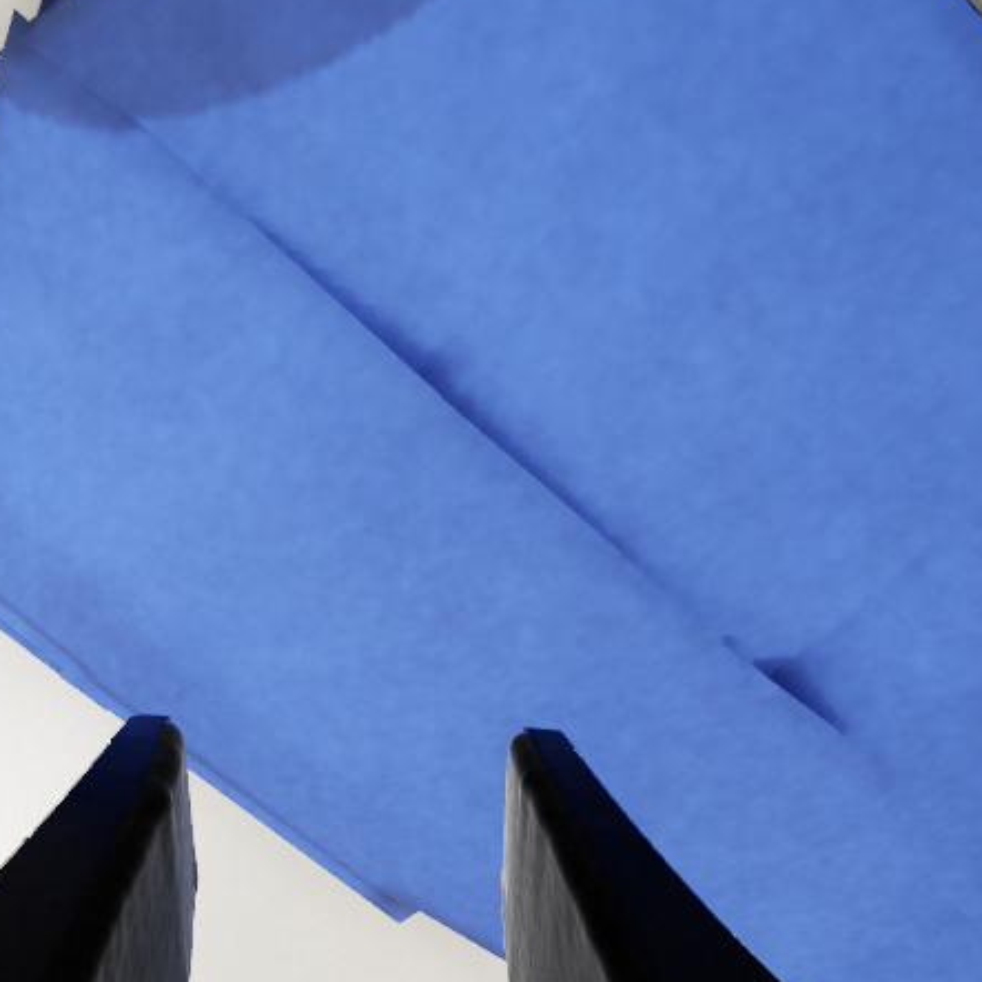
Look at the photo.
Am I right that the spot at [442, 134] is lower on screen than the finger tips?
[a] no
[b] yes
[a] no

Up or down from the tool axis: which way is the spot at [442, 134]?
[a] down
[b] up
[b] up

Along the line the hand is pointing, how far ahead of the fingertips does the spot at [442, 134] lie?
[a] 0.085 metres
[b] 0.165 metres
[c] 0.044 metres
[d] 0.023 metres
[c] 0.044 metres

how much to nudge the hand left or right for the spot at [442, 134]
right: 0.011 metres

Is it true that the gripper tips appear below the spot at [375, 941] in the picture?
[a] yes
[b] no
[b] no

